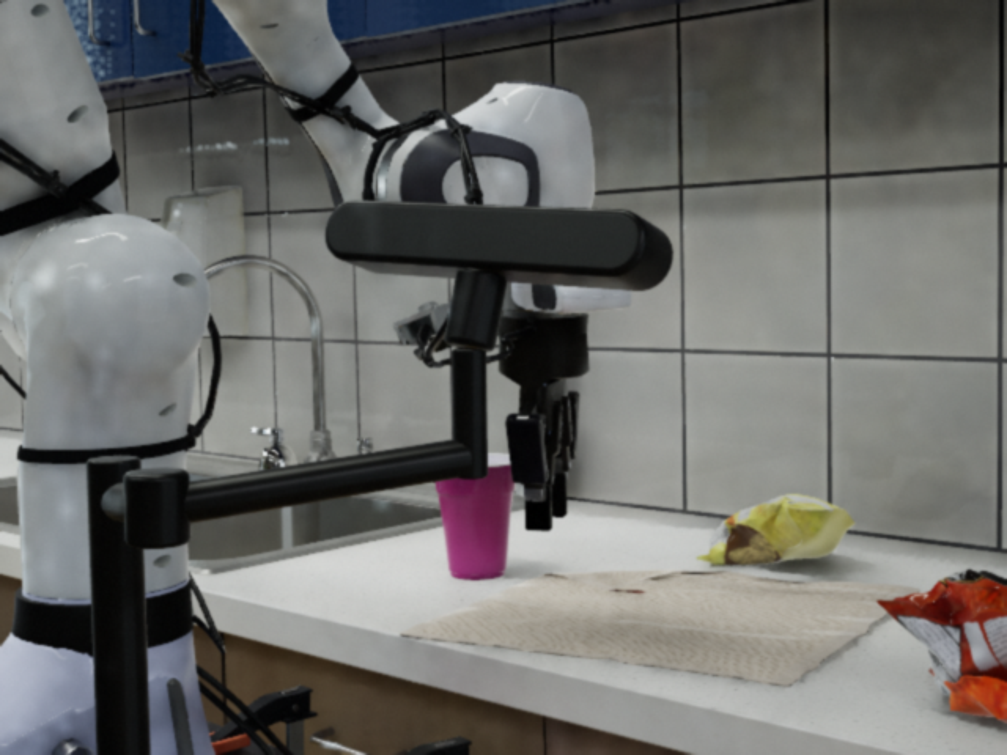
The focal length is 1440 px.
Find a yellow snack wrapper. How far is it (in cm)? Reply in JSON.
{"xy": [765, 527], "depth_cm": 143.5}
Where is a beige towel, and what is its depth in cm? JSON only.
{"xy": [617, 611], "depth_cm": 128.9}
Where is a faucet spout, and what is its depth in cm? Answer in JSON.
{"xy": [318, 406], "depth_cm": 212.5}
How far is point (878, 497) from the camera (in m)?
1.61
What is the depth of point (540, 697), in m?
1.12
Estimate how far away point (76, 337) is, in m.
0.86
